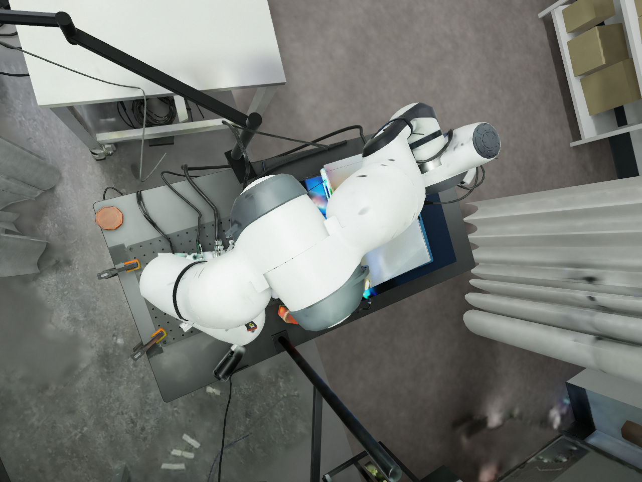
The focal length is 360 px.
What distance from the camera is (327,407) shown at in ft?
6.984

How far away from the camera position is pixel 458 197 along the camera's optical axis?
8.123ft

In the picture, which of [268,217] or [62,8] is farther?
[62,8]

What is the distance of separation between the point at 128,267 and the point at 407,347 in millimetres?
1810

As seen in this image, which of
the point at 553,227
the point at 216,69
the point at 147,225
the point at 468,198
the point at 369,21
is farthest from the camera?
the point at 468,198

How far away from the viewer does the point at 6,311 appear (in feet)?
5.303

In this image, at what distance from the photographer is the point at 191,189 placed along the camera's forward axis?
3.560ft

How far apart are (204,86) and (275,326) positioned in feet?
2.695

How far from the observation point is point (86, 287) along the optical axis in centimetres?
172.2

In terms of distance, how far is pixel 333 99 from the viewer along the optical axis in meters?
2.171

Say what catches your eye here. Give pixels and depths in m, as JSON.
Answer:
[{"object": "octagonal orange coaster", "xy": [105, 220], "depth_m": 0.998}, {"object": "thick black cable", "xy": [213, 206], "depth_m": 1.056}]

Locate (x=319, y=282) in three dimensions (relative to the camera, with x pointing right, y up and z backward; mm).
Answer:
(-2, -51, -445)

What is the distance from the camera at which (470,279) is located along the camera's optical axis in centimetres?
250.2

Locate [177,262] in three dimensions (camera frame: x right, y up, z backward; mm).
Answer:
(-264, -39, -673)

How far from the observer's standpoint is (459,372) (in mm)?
2458

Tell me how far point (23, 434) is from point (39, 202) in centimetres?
103.9

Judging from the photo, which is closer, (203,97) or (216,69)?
(203,97)

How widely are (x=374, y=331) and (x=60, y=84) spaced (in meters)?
1.898
